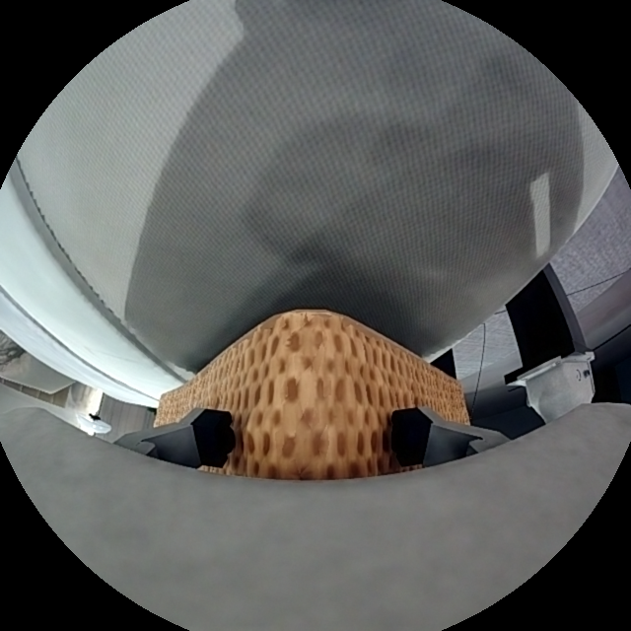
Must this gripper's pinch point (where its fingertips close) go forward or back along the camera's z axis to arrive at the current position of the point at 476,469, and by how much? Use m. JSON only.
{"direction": "back", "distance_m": 0.056}

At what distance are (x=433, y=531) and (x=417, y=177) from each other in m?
0.114

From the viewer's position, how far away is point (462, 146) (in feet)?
0.212

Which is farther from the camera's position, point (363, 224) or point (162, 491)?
point (363, 224)

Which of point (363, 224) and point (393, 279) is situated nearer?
point (363, 224)

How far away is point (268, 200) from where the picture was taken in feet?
0.323

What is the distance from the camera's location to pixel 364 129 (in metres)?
0.069

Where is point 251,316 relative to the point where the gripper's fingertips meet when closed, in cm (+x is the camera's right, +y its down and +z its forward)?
(-5.0, -4.4, 10.0)

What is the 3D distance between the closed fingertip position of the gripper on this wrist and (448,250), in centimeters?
11.8

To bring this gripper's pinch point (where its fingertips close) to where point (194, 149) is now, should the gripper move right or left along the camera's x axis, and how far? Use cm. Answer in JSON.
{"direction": "left", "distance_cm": 5.0}

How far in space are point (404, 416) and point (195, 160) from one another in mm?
135

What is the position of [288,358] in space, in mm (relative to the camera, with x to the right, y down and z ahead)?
(-9, 15, 80)

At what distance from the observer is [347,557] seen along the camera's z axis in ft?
0.057

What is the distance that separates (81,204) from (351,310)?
0.211m

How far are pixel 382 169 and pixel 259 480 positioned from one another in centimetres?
11.0

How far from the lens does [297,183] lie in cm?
9.1

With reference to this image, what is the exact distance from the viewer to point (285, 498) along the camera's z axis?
0.094 ft

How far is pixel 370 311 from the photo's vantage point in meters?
0.175

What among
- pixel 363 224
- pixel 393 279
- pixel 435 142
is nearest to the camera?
pixel 435 142

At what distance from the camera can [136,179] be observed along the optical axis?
8.0cm

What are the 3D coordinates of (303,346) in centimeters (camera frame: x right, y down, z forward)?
(-0.4, 1.1, 8.3)

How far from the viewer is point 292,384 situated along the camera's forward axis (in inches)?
2.96

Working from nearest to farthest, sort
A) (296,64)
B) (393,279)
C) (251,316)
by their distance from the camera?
1. (296,64)
2. (393,279)
3. (251,316)

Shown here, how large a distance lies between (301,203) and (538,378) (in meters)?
0.488

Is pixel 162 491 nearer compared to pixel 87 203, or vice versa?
pixel 162 491

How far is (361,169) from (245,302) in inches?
4.79

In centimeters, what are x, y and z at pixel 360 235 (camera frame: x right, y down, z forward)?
(2.3, -4.2, 11.5)
